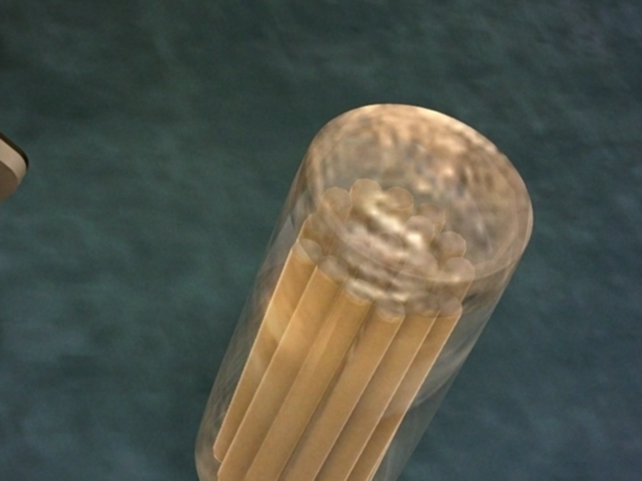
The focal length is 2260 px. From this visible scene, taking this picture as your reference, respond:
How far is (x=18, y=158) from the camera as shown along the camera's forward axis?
49.7 cm

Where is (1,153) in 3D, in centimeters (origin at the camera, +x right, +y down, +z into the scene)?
(-7.0, -1.9, 49.4)

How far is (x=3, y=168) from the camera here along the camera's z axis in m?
0.49

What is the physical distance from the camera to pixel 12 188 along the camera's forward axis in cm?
49.8

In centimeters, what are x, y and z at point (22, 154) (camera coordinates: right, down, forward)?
(-6.6, -1.9, 49.8)

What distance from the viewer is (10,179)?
1.629 ft

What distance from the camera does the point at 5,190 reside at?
49.9cm

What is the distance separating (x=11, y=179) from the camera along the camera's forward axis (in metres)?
0.50

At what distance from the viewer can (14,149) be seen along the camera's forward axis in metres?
0.50

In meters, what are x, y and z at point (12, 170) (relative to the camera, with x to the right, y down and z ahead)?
(-0.067, -0.015, 0.494)

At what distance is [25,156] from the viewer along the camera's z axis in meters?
0.50

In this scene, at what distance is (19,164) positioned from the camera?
497mm
